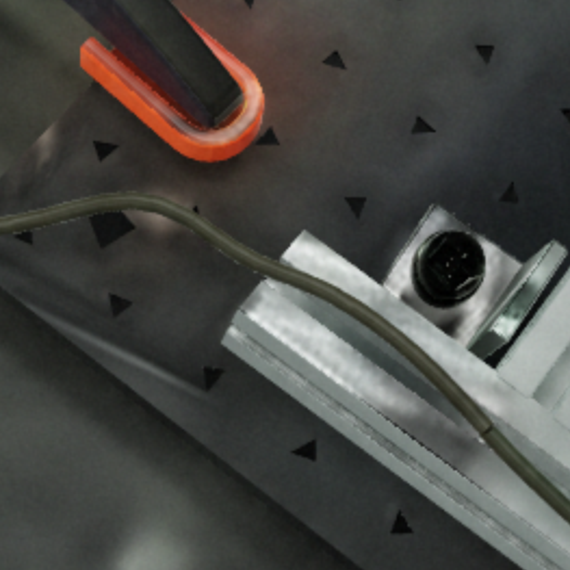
The actual distance between point (252,380) and point (185,167) is close to 5.1cm.
The depth of point (185,167) is 31.7cm.
The camera's distance to point (252,380) comes out to 30.3cm.
